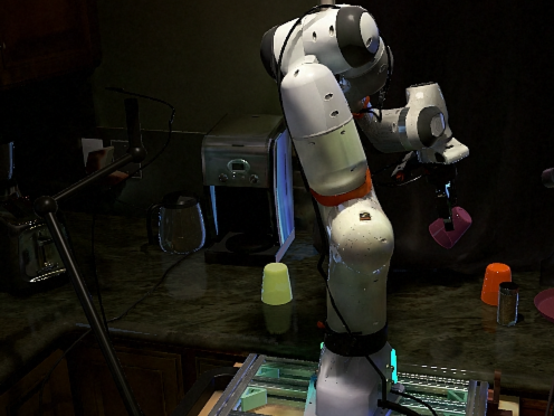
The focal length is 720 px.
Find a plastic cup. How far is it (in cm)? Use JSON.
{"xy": [441, 236], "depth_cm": 173.1}
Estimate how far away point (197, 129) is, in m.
2.17
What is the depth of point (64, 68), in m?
1.92
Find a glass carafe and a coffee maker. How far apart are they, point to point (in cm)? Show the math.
Glass carafe: pixel (174, 216), depth ≈ 198.6 cm
Coffee maker: pixel (254, 216), depth ≈ 207.5 cm
Offset across the image ≈ 20.5 cm
Depth offset = 207.5 - 198.6 = 8.9 cm
Total distance = √(offset across the image² + depth offset²) = √(20.5² + 8.9²) = 22.3 cm
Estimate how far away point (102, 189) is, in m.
2.32
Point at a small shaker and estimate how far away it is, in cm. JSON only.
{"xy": [503, 313], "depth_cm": 163.4}
